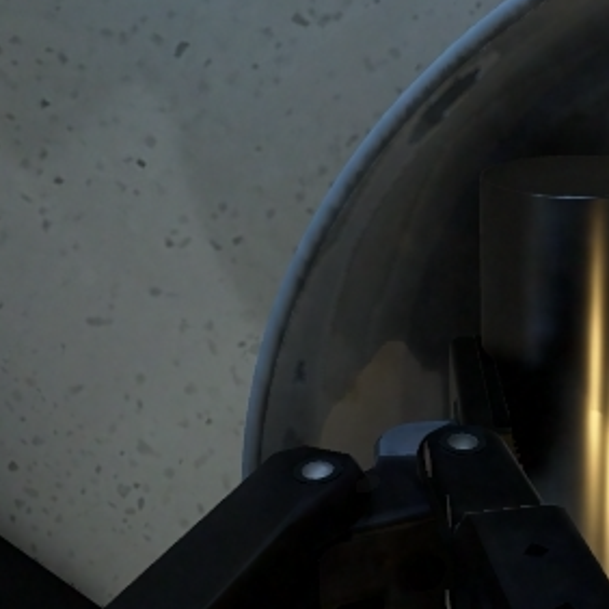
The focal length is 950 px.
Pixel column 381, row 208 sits 136 mm from the camera.
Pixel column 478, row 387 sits 143 mm from the camera.
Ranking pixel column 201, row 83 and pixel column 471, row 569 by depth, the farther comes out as pixel column 201, row 83.
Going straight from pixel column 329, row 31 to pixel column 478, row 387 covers 111 mm.
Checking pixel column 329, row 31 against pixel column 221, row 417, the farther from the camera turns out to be pixel column 221, row 417.
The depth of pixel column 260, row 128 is 234 mm.
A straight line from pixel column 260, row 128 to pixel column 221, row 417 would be 81 mm long.
